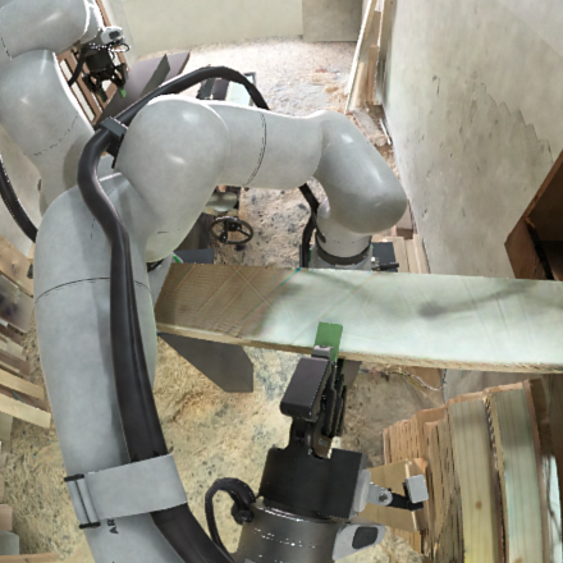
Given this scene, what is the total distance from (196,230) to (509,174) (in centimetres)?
148.0

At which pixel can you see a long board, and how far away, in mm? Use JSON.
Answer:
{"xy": [188, 300], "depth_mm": 428}

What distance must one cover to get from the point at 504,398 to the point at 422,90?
5.041 feet

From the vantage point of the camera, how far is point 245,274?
0.417m

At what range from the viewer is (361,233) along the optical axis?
53.4cm

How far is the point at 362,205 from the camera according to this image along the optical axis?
0.489 m

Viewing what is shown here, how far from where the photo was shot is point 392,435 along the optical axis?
1.324 meters

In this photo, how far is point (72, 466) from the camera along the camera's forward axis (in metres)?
0.169

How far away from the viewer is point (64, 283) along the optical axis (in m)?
0.243

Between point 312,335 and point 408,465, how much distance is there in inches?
31.11

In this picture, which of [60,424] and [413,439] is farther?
[413,439]

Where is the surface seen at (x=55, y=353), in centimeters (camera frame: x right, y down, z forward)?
(-15.5, 4.8, 21.1)

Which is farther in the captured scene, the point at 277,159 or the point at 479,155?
the point at 479,155

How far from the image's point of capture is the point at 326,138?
0.524 m

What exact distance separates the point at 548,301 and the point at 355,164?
33.0 centimetres

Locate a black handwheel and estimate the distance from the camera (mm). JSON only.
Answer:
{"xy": [222, 238], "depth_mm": 1224}

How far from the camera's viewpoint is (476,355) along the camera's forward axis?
0.937ft

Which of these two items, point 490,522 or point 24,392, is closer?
point 490,522

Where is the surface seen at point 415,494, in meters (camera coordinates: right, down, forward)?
(0.097, 0.163, 0.228)
